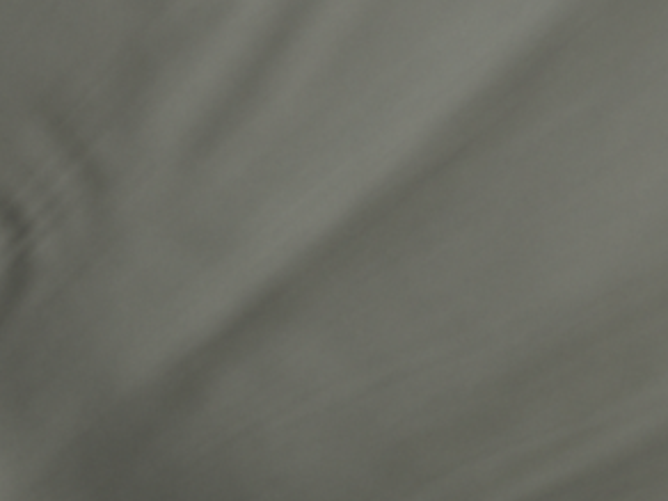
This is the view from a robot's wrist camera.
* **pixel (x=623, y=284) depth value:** 0.254 metres
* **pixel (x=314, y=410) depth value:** 0.300 metres
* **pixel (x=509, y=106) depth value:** 0.247 metres
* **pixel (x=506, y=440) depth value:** 0.281 metres
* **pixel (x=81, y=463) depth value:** 0.342 metres
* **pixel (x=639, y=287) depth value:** 0.252 metres
